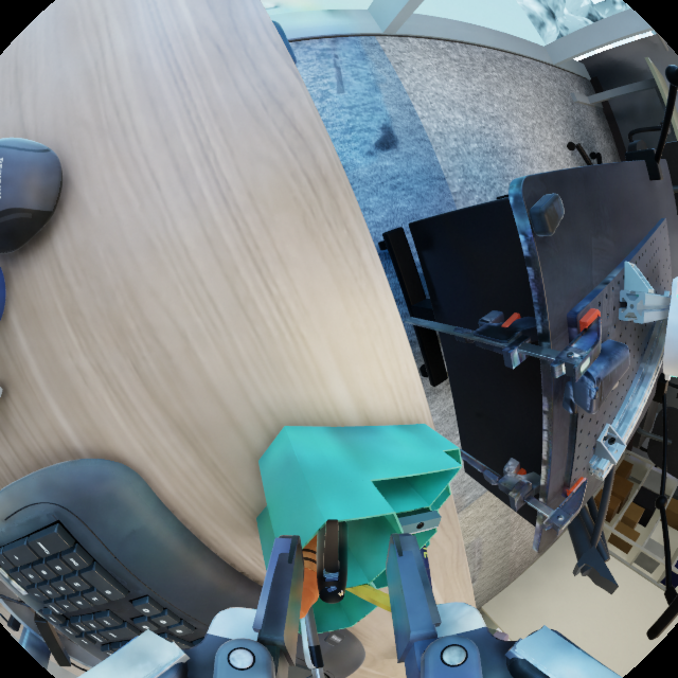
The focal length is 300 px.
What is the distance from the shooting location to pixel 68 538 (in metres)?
0.11

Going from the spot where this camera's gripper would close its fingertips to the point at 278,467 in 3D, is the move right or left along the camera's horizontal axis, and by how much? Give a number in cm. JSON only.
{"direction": "left", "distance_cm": 3.5}

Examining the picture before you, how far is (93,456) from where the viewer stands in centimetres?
14.2

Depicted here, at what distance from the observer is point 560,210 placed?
0.20 metres

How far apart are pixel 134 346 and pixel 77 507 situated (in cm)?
11.3

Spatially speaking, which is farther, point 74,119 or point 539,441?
point 539,441

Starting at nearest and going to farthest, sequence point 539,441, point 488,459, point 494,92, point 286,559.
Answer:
1. point 286,559
2. point 539,441
3. point 488,459
4. point 494,92

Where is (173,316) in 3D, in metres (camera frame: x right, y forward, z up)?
(-0.090, 0.148, 0.012)

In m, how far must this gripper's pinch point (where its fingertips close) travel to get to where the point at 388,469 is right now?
0.07

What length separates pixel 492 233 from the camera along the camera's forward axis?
31.0 cm

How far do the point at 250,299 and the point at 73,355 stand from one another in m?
0.12

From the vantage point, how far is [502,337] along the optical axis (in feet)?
0.97

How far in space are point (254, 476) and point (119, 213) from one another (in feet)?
0.59

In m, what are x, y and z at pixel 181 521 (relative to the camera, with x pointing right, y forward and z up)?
(-0.111, 0.168, -0.129)

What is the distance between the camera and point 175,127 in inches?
4.99

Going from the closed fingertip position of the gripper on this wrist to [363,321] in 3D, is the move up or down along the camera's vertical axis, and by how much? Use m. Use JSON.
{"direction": "up", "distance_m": 0.078}

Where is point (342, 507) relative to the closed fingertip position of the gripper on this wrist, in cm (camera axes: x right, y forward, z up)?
(0.0, 3.0, -0.1)

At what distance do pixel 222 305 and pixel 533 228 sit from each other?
0.25 metres

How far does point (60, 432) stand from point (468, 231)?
1.472ft

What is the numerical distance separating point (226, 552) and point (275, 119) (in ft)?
0.98

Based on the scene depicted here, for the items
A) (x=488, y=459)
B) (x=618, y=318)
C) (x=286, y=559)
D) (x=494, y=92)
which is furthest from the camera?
(x=494, y=92)

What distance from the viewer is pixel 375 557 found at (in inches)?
4.96

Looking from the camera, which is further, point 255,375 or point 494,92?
point 494,92

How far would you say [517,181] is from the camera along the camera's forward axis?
0.685ft

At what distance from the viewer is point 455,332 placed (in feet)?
1.20

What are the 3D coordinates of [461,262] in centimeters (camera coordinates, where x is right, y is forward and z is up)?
(16.7, 38.4, 10.5)

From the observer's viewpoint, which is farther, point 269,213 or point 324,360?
point 324,360
